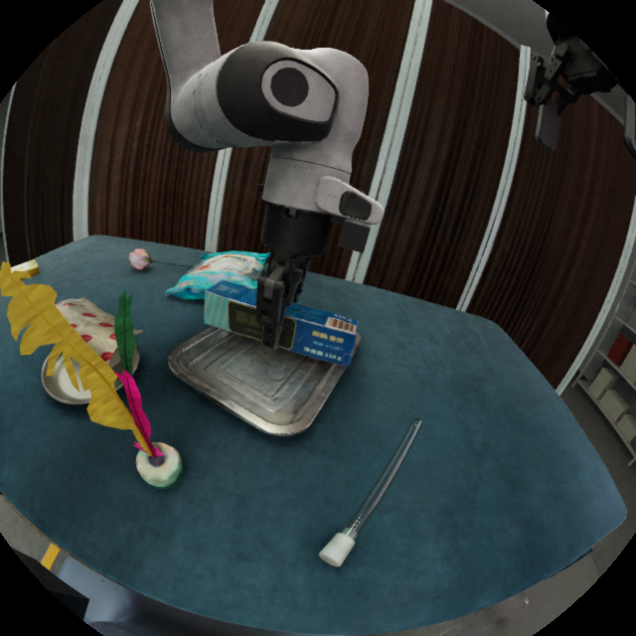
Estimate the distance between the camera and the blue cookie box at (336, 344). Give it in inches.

12.4 inches

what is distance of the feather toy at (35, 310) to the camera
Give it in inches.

2.7 inches

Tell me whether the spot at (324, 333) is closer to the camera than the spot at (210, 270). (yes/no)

Yes

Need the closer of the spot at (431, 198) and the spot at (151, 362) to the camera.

The spot at (151, 362)

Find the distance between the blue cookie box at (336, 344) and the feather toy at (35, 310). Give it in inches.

11.4 inches

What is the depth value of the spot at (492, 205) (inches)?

26.7 inches

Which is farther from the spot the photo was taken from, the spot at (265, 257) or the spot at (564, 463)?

The spot at (265, 257)

